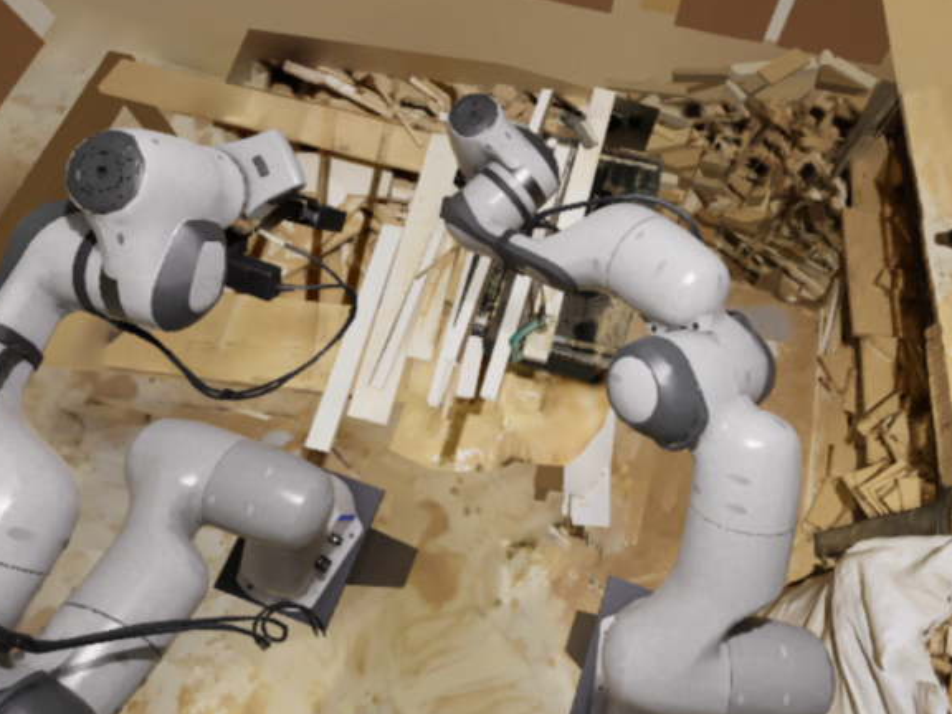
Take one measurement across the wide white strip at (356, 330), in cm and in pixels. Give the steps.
True size: about 55.3 cm
Opposite edges: (317, 449), (391, 226)
Apparent size = sqrt((391 - 317)^2 + (449 - 226)^2) = 235 px
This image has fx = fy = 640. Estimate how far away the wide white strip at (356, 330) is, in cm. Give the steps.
Distance from the camera = focal length * true size / apparent size = 640 * 55.3 / 235 = 150.6 cm
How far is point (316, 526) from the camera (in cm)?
75.0
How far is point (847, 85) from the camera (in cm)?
207.6
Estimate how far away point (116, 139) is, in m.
0.52
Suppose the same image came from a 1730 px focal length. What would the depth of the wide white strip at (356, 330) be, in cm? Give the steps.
Distance from the camera = focal length * true size / apparent size = 1730 * 55.3 / 235 = 407.1 cm
